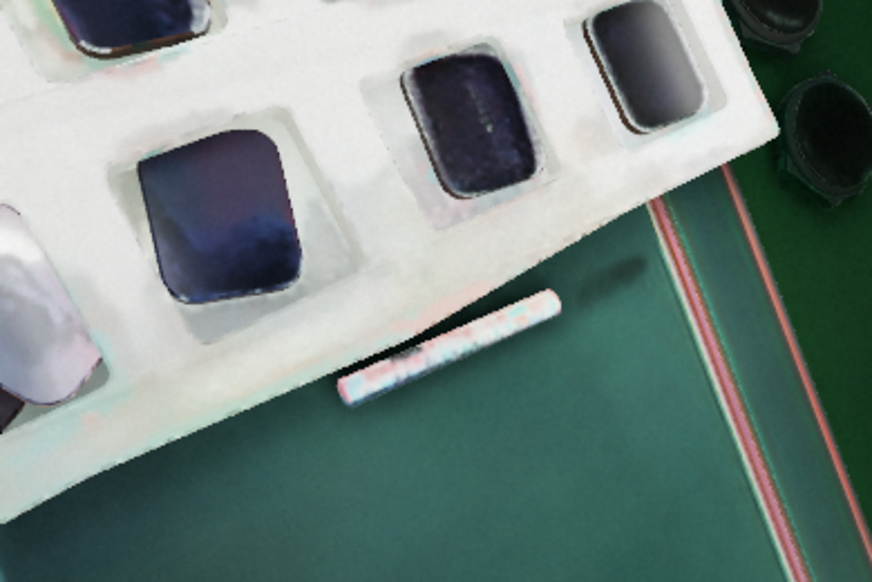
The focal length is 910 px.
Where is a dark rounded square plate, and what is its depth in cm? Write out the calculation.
Pixel: (220, 207)
Edge pixels: (203, 139), (238, 297)
Size in the image = √((238 − 203)² + (297 − 139)²) = 162 px
Real size ≈ 4.6 cm
Depth = focal length × real size ÷ size in the image = 910 × 4.6 ÷ 162 = 25.8 cm
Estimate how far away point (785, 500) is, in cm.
37.0
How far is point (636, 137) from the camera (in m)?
0.327
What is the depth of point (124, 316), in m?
0.238
